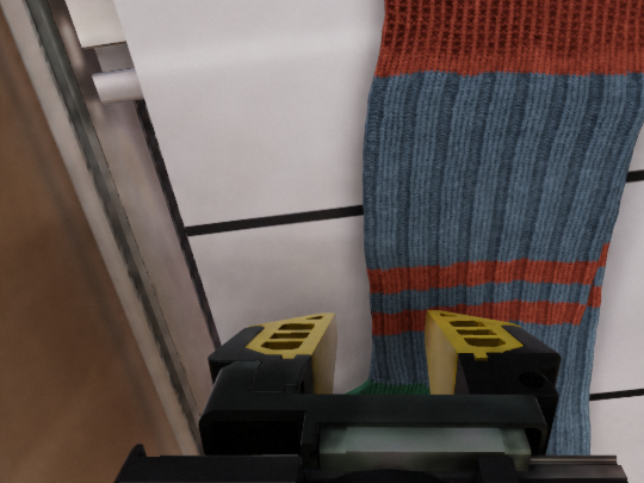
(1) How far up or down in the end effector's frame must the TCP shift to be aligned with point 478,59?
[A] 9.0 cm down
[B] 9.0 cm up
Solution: [B] 9.0 cm up
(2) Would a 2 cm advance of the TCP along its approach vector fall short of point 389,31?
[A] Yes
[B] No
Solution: [B] No
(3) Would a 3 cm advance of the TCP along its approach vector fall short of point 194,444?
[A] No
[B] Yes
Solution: [B] Yes
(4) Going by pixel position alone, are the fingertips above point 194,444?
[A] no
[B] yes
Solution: [B] yes
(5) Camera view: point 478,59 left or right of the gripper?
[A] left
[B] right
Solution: [B] right
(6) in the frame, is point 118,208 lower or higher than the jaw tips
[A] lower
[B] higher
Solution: [B] higher
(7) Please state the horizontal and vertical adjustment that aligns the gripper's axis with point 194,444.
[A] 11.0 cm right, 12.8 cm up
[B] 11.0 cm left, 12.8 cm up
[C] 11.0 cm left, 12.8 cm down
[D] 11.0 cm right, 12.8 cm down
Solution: [C] 11.0 cm left, 12.8 cm down
